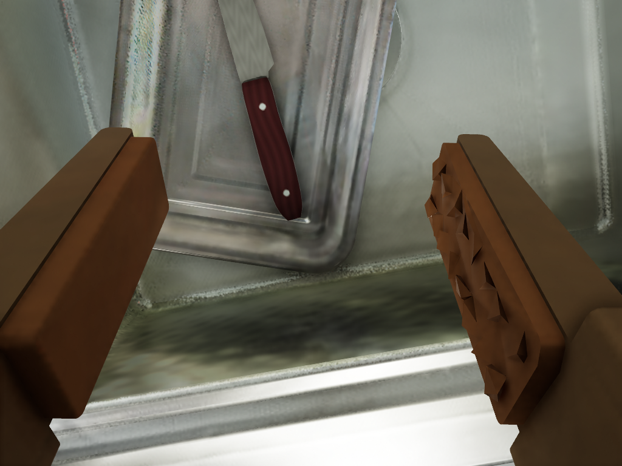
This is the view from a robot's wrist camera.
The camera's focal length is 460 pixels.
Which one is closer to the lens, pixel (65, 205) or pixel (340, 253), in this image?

Pixel (65, 205) is nearer.

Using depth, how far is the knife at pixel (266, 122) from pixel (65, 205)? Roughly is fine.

roughly 13 inches

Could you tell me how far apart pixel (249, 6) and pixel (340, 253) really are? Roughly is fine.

Roughly 8 inches.

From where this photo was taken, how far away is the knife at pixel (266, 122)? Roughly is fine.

Roughly 15 inches from the viewpoint.

